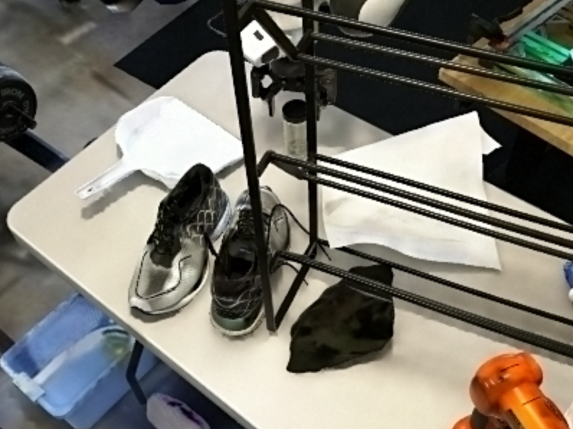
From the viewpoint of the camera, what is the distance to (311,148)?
1017 millimetres

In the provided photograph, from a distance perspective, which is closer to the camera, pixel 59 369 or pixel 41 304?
pixel 59 369

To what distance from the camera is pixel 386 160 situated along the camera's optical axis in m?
1.280

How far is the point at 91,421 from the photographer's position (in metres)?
1.899

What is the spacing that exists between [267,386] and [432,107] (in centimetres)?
183.4

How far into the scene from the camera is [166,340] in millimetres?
1114

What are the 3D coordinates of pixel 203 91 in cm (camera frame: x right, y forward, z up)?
(-17.4, 148.8, 25.3)

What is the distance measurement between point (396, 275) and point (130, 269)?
0.455 m

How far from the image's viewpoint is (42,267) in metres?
2.294

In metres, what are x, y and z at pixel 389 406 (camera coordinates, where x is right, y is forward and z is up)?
(0.152, 1.029, -0.284)

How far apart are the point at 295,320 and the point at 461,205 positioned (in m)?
0.359

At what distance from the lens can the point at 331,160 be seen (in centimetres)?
100.8

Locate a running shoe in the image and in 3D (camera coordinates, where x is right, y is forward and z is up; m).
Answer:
(169, 255), at (-0.193, 1.141, -0.068)

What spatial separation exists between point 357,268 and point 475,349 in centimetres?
21.9

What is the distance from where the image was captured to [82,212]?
1.295 m

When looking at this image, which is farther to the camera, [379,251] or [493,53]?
[379,251]

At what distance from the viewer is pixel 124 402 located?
1966 millimetres

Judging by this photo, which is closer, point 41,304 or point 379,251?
point 379,251

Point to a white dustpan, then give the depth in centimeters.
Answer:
(151, 128), 142.1 centimeters
